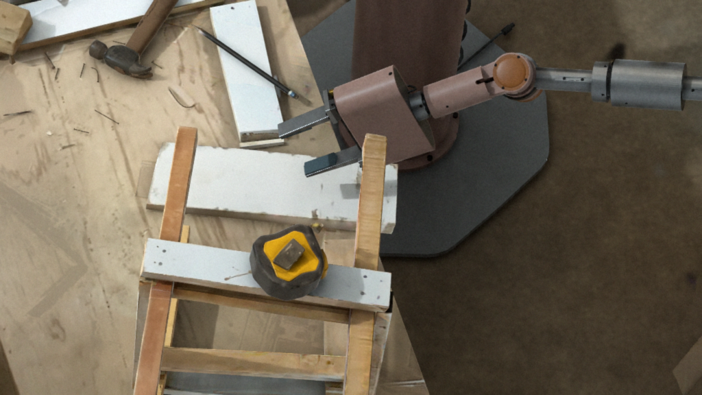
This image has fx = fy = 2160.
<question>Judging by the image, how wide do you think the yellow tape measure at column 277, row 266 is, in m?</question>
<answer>0.09m</answer>
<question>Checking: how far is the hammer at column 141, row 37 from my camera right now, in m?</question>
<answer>2.96m</answer>
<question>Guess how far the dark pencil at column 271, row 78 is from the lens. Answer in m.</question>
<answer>2.94m</answer>
